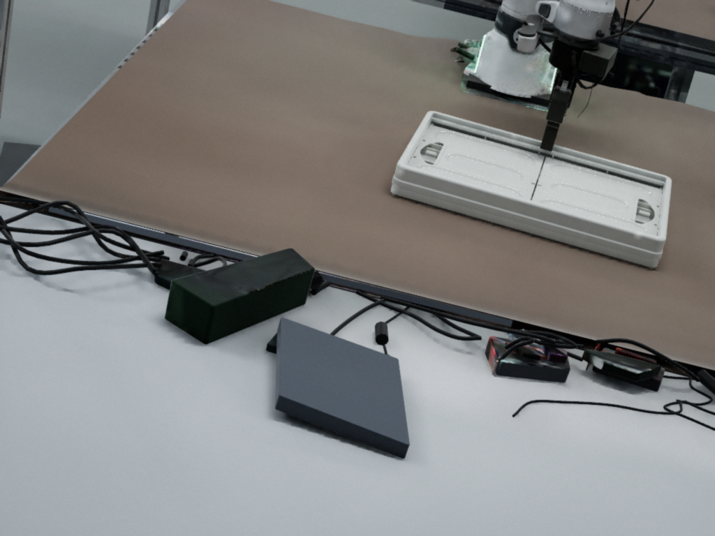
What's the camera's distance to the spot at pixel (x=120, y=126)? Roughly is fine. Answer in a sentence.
Along the camera's viewing axis, the spot at pixel (x=120, y=126) is 2.4 m out.
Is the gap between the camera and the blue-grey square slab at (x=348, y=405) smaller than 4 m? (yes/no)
yes
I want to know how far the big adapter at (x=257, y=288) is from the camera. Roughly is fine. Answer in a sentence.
The z-distance from the camera to the big adapter at (x=257, y=288) is 1.9 m.
